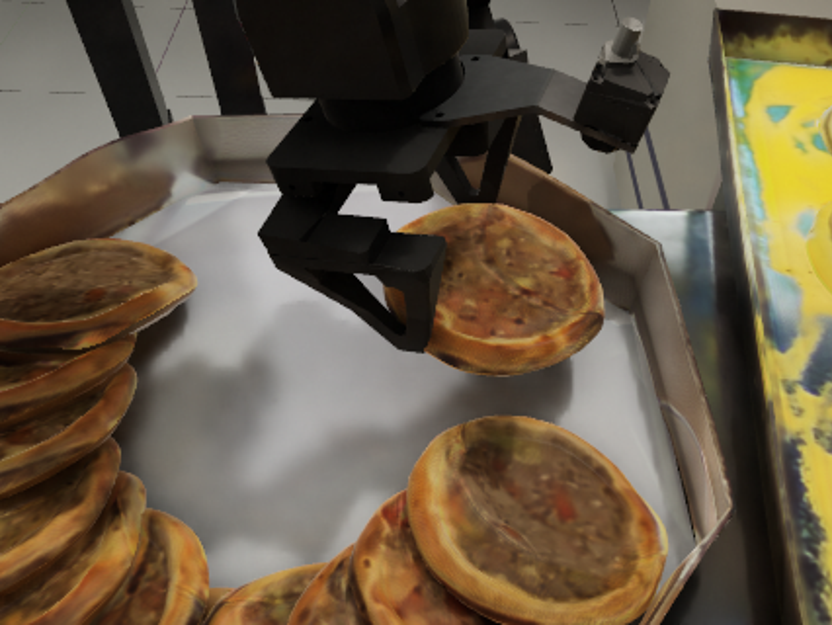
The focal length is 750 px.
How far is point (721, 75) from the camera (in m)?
0.51
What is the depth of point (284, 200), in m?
0.28
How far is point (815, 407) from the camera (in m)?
0.38
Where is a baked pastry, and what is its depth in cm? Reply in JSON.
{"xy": [502, 541], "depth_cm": 29.3}
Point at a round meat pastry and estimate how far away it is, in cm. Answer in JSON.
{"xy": [541, 288], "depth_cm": 35.8}
